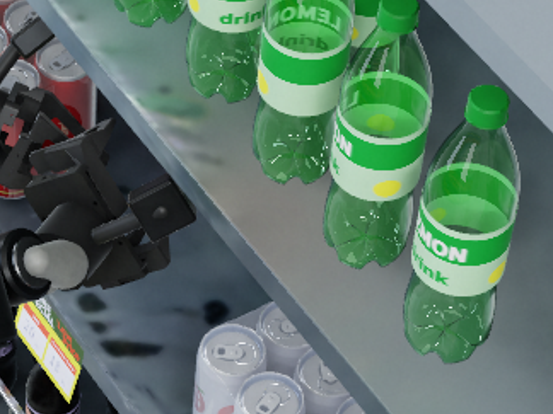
quick q: the surface at (86, 51) under 4m from the cam? (yes/no)
Answer: Yes.
Estimate how far from the lens the surface at (139, 210) is.
Answer: 2.05m.
Is the surface at (282, 222) out past 4.5m from the camera? (yes/no)
Answer: No.
Is the camera more than 4m away from the surface at (412, 143)? (yes/no)
Answer: No.
does the surface at (116, 241) exceed 4.6m in distance from the camera
(yes/no)
Answer: No.
Estimate depth: the surface at (234, 19).
Answer: 1.93m.
